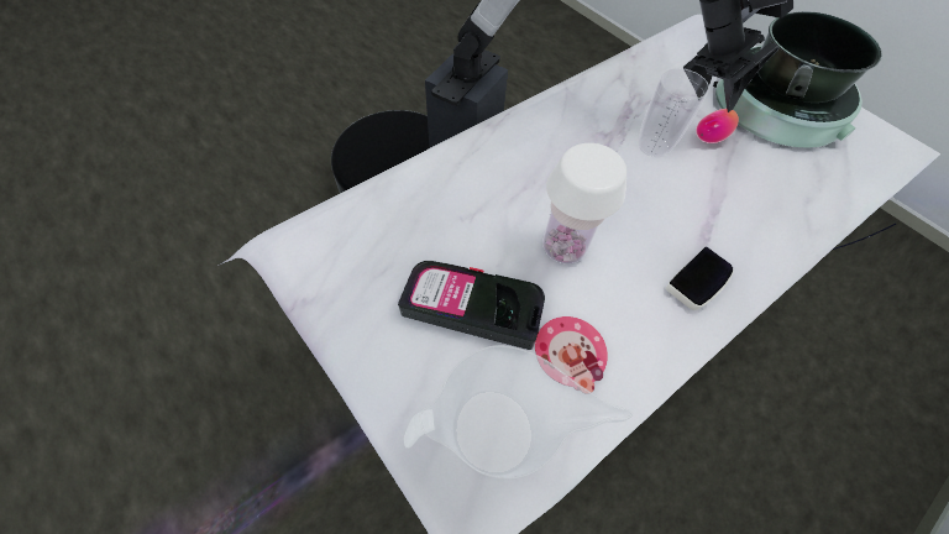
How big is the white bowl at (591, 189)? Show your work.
True span ≈ 10.9 cm
Edges: (547, 181), (626, 181)
Apparent span = 626 - 547 = 79 px
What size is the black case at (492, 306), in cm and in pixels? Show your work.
True span ≈ 21.7 cm
Edges: (406, 284), (540, 319)
Apparent span = √((540 - 406)² + (319 - 284)²) = 138 px
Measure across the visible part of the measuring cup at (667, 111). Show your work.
True span ≈ 8.3 cm
Edges: (650, 103), (690, 123)
Apparent span = √((690 - 650)² + (123 - 103)²) = 45 px
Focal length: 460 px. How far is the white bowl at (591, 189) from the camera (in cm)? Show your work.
Depth = focal length · true span / apparent span = 460 · 10.9 / 79 = 63.5 cm
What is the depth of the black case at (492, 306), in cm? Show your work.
Depth = focal length · true span / apparent span = 460 · 21.7 / 138 = 72.3 cm
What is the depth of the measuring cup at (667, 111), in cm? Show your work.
Depth = focal length · true span / apparent span = 460 · 8.3 / 45 = 84.8 cm
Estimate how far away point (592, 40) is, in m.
2.353
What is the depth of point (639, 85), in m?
1.063
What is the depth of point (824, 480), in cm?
130.2
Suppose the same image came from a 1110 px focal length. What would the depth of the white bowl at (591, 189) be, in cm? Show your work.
Depth = focal length · true span / apparent span = 1110 · 10.9 / 79 = 153.2 cm
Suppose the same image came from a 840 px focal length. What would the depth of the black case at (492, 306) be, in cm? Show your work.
Depth = focal length · true span / apparent span = 840 · 21.7 / 138 = 132.1 cm
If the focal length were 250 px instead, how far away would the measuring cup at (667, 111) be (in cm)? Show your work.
Depth = focal length · true span / apparent span = 250 · 8.3 / 45 = 46.1 cm
